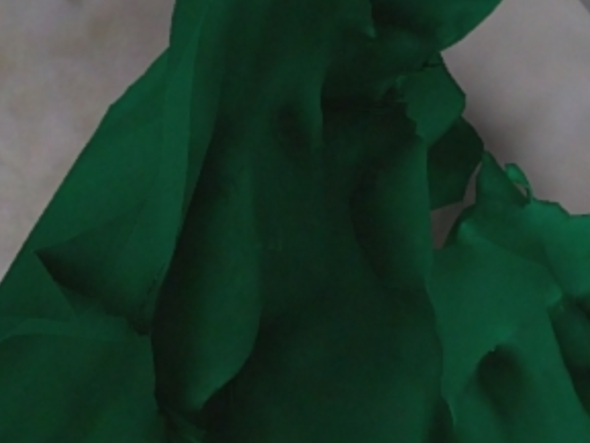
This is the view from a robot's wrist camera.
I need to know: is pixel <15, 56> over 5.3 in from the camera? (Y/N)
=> Y.
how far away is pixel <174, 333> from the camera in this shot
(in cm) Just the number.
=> 9.9
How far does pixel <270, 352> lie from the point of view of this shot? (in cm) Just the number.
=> 10.0
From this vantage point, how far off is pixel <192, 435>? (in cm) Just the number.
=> 9.8
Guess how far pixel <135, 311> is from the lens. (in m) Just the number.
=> 0.089
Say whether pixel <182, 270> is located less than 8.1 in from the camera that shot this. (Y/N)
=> Y.
